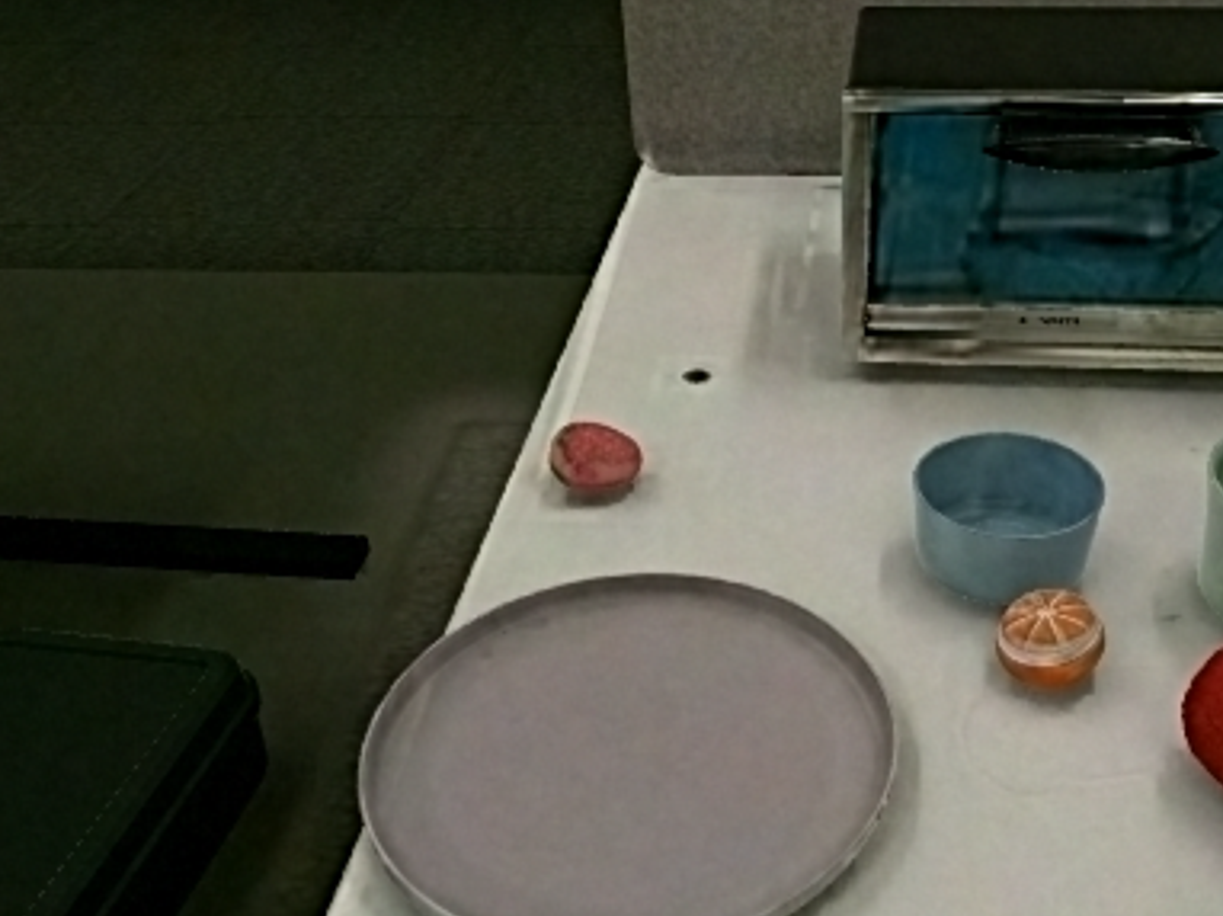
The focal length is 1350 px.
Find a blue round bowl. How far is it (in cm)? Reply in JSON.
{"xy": [1026, 504], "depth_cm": 86.4}
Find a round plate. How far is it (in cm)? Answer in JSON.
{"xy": [609, 773], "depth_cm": 68.8}
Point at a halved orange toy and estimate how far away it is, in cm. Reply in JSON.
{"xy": [1032, 645], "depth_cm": 71.9}
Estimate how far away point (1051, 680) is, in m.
0.72
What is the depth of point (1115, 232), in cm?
93.7
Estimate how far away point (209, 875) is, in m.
1.39
